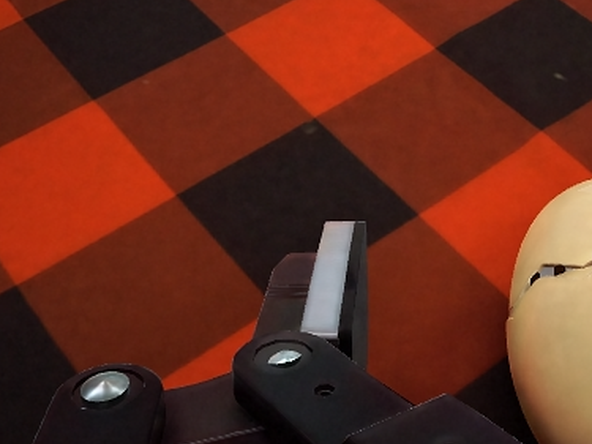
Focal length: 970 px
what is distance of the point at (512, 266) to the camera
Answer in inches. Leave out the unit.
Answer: 8.5
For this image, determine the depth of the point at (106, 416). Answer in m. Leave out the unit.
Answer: 0.104
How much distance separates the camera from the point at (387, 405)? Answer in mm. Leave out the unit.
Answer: 103
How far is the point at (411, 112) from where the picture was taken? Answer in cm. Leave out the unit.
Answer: 24.6
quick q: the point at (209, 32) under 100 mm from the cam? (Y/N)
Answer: N
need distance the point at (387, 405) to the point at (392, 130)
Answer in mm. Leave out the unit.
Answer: 147
